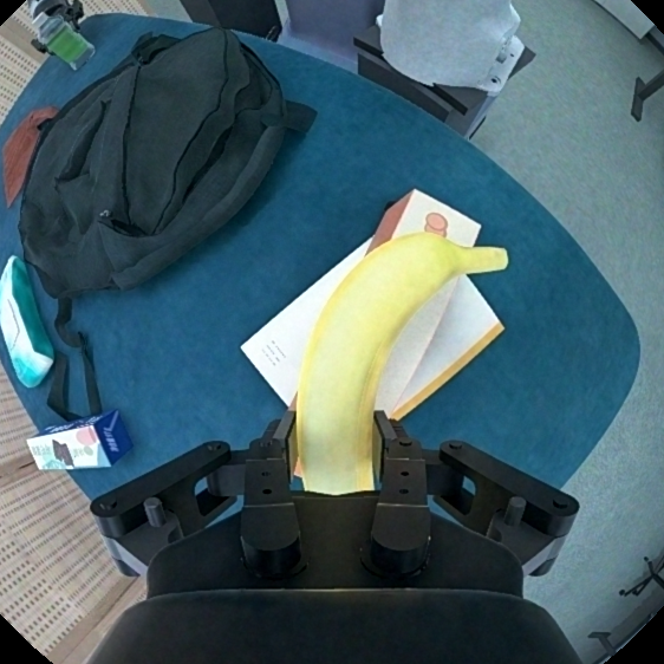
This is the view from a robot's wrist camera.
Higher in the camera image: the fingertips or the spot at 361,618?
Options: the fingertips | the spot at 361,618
the fingertips

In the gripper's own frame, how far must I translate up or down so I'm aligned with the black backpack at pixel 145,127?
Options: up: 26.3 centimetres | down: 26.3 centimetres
up: 26.3 centimetres

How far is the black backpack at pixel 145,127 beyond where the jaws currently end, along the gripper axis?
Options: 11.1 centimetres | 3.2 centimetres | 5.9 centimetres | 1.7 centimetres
11.1 centimetres

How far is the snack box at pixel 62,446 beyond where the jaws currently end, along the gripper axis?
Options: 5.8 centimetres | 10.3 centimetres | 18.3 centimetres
10.3 centimetres

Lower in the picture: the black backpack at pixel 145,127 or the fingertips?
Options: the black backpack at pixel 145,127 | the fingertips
the fingertips

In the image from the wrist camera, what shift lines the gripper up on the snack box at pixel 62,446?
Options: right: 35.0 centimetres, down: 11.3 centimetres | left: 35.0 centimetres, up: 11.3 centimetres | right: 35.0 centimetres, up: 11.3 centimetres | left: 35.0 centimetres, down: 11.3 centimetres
left: 35.0 centimetres, down: 11.3 centimetres

